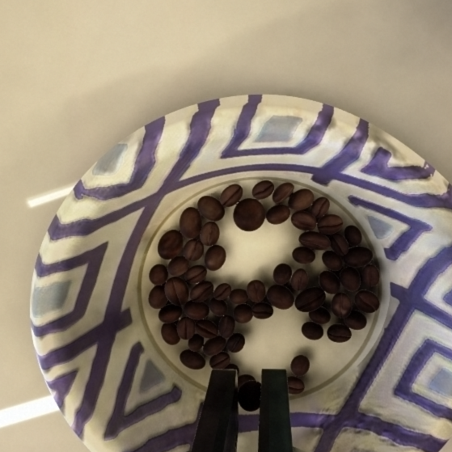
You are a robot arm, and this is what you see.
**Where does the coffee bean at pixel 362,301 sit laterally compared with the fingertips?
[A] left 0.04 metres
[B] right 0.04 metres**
B

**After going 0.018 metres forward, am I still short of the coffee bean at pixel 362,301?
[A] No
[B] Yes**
B

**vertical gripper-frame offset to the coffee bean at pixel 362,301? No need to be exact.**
up 0.01 metres

